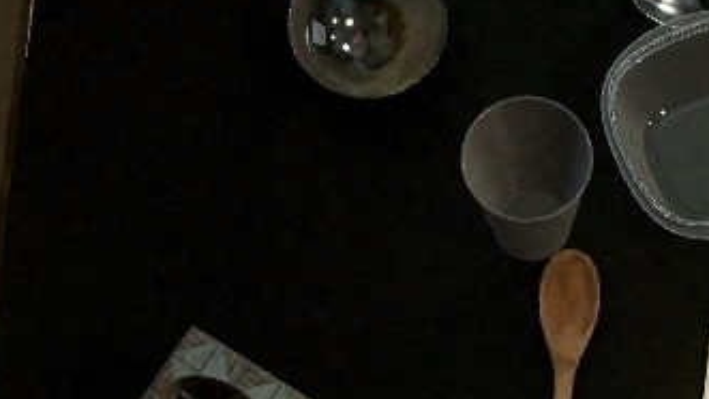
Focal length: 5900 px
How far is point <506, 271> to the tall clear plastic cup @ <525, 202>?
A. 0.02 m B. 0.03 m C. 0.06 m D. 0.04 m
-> C
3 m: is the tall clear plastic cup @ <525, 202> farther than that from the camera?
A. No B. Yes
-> B
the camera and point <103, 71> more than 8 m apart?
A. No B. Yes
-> A
